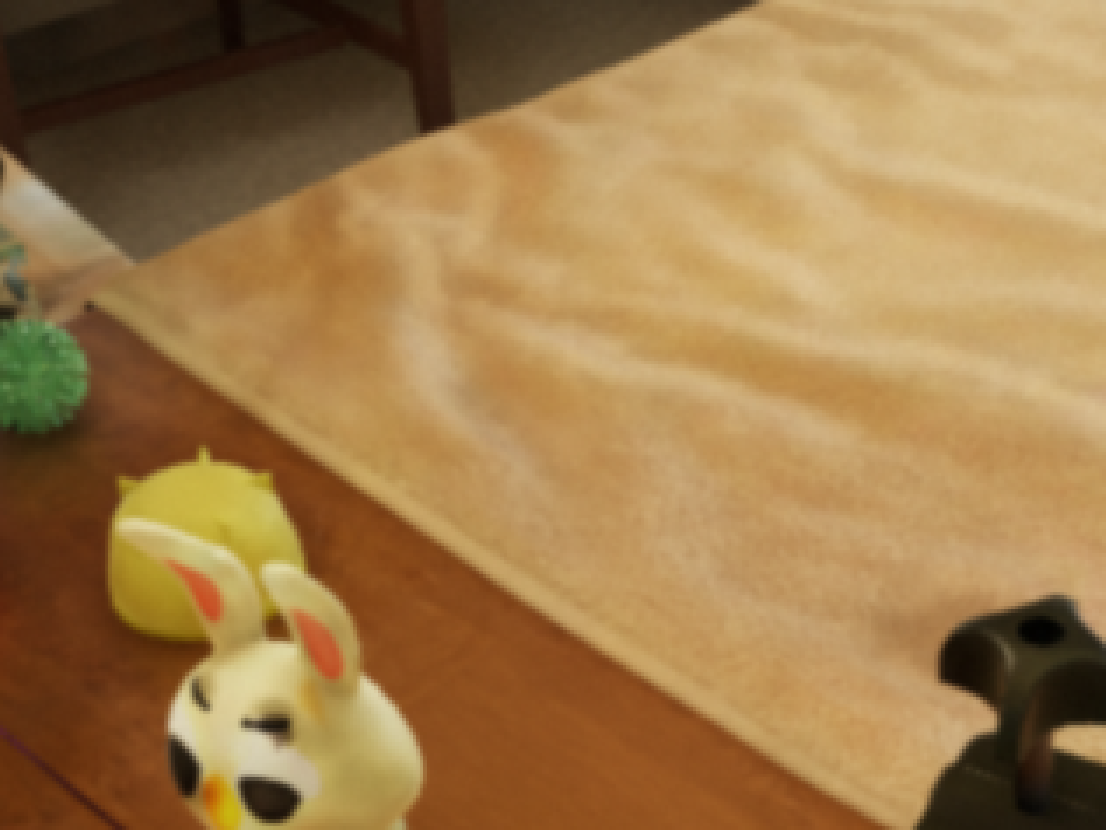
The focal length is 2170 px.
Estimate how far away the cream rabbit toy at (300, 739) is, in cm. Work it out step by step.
Real size ≈ 5.4 cm
Edge pixels: (168, 764), (401, 721)
Size in pixels = √((401 - 168)² + (764 - 721)²) = 237 px
Depth = focal length · real size / size in pixels = 2170 · 5.4 / 237 = 49.4 cm
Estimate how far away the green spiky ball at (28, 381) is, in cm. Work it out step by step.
Real size ≈ 4.0 cm
Edge pixels: (28, 319), (28, 433)
Size in pixels = 433 - 319 = 114 px
Depth = focal length · real size / size in pixels = 2170 · 4.0 / 114 = 76.1 cm
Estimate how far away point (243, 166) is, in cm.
250.5
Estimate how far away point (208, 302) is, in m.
0.80
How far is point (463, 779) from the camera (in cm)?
61.3
